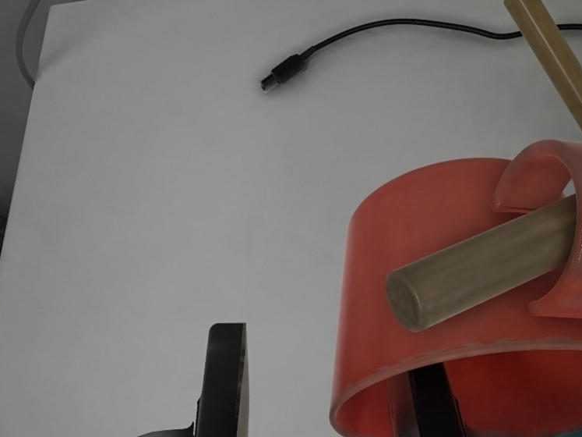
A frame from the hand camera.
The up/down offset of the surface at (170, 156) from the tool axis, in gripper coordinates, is 11.6 centimeters down.
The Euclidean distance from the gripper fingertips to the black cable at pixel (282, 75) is 41.0 centimeters.
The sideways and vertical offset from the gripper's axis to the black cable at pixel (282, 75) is 1.0 centimeters left and 6.4 centimeters down.
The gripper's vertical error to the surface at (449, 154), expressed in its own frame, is 9.6 centimeters down.
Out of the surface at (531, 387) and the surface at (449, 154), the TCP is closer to the surface at (531, 387).
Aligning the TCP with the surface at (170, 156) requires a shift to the left.
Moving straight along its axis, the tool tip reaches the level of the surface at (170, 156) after 38.5 centimeters.
